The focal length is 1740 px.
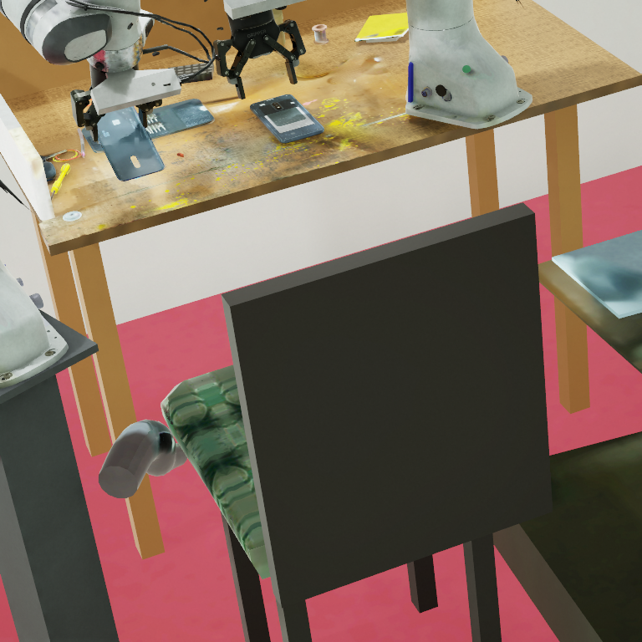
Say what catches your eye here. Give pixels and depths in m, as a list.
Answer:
- flat yellow square (385,28): 3.245 m
- phone back cover (115,143): 2.785 m
- screwdriver bit case (172,122): 3.027 m

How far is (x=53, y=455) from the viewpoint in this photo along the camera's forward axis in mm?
2522

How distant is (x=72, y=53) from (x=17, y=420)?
54.1cm

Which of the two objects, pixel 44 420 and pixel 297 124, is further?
pixel 297 124

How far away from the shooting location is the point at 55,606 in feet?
8.616

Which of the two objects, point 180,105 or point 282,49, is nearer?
point 282,49

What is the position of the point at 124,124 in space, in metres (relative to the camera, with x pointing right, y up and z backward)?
(-0.318, 0.317, -2.811)

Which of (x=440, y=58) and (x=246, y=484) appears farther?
(x=440, y=58)

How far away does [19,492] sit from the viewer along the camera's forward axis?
8.212 feet

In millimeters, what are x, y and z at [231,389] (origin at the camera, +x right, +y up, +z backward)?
(-141, -110, -2762)

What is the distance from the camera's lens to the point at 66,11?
98.75 inches

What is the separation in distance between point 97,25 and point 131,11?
0.065 meters

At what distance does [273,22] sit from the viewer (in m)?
2.871

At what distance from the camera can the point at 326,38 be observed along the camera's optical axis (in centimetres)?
325.1

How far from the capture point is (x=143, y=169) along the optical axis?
2752 mm

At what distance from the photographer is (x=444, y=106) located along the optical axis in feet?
9.496

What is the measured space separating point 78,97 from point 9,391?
569 mm

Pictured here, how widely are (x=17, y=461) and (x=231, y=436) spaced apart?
1.137ft
